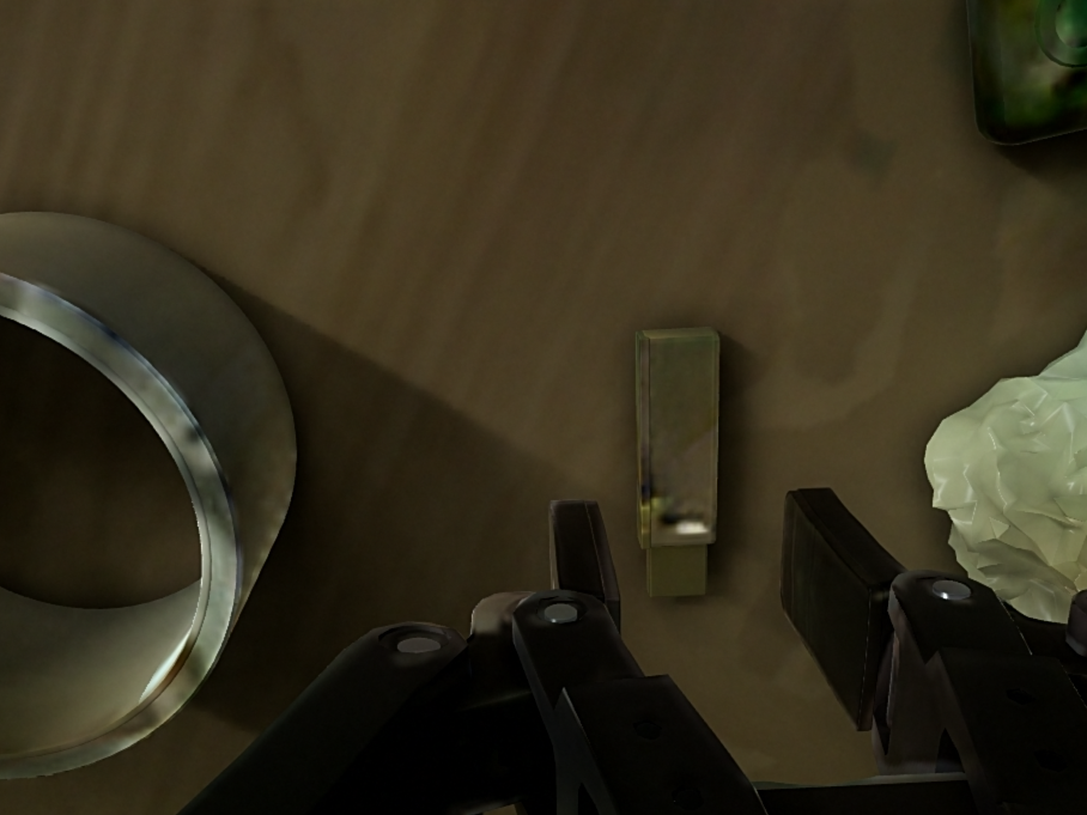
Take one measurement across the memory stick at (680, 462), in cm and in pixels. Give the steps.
Real span ~ 1.6 cm
Endpoints: (637, 462), (717, 462)
Span in pixels = 717 - 637 = 80 px
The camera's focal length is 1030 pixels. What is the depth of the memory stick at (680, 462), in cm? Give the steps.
Distance = focal length * real span / span in pixels = 1030 * 1.6 / 80 = 20.6 cm
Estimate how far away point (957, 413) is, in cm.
20.7
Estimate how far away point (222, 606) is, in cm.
16.5
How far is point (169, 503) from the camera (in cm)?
21.2
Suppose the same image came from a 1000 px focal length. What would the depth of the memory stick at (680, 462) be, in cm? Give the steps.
Distance = focal length * real span / span in pixels = 1000 * 1.6 / 80 = 20.0 cm
